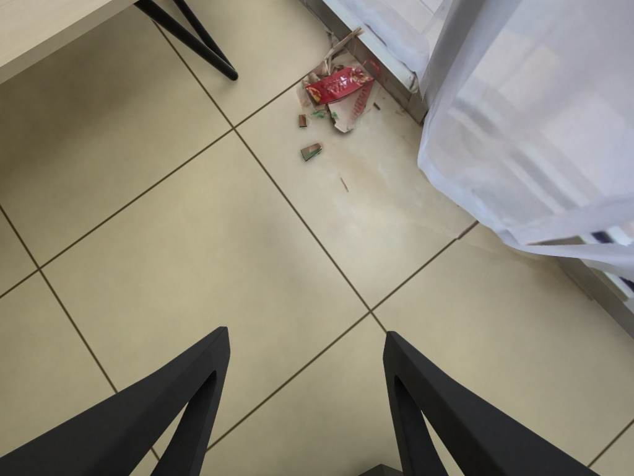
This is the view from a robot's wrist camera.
<question>fingertips to pixel <386, 474>, forward component along the tool axis only?</question>
<answer>Approx. 13.7 cm</answer>
<question>How much does the wrist need to advance for the fingertips to be even with pixel <36, 21>?</question>
<answer>Approx. 24.2 cm</answer>
<question>Which way must you shift to be aligned with pixel <386, 474>: left or right?</question>
<answer>Right</answer>
<question>gripper to pixel <36, 21>: go left or go right?</question>
<answer>Left</answer>
<question>what's the in-plane offset to pixel <53, 4> from the tool tip's line</question>
<answer>Left: 24.6 cm, up: 17.3 cm</answer>
